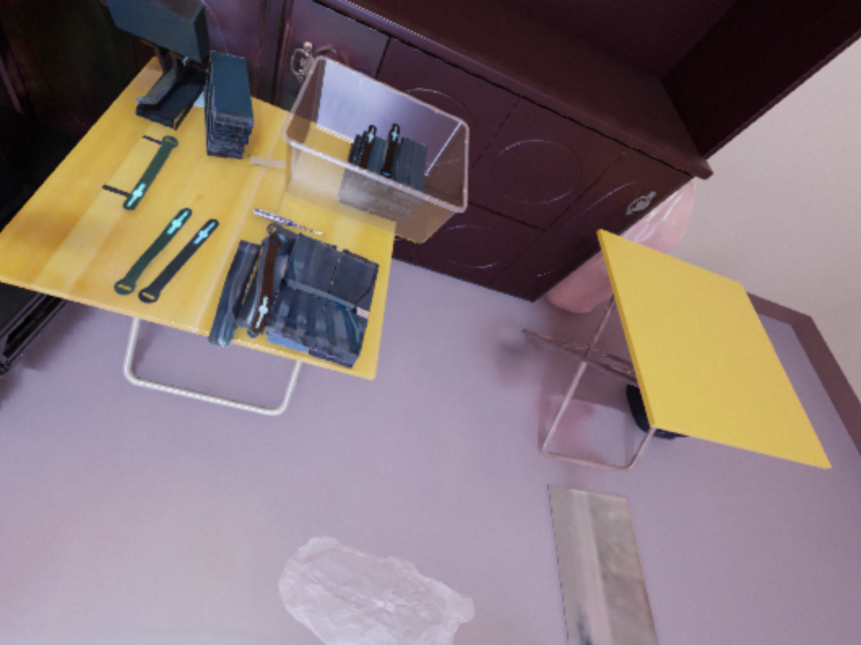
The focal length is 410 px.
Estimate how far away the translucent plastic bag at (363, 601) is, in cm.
92.8
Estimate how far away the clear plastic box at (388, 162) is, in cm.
75.0
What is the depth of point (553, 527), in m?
1.240
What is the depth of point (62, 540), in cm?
83.6
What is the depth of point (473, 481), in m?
1.220
